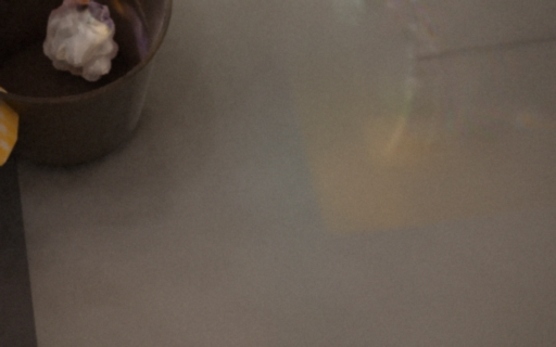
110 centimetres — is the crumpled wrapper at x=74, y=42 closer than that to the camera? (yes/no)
no
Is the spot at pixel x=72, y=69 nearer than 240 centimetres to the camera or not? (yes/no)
yes
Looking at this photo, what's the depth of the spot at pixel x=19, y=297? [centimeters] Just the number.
178
